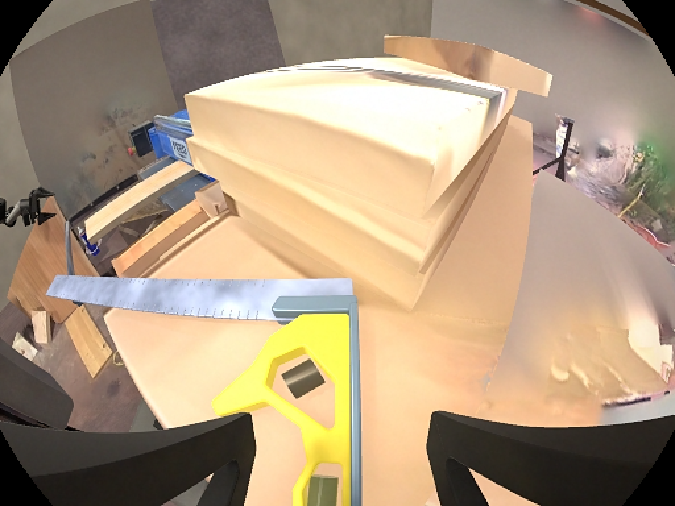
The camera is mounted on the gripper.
Need the left-right offset of the spot at (211, 348) wrt the fingertips. Measure in centimetres. A rough figure will do. Digits only. Use signs: + is right.
=> -7
Align with the wooden board located at (396, 115): left or right?
=> right
Am I, at my fingertips, closer than 16 centimetres to the spot at (197, 324)? Return a boolean.
=> true
Along the direction of approach, how far does the wooden board located at (396, 115) lie ahead of the tips in centimetres? A rough figure will do. Digits only.
=> 1
The spot at (381, 236): nearer than 20 centimetres to the end effector's fingertips? Return a boolean.
=> true
How far away along the pointing direction is the spot at (211, 348) from the gripper fingertips in centimetres? A rough figure will do. Digits only.
=> 6
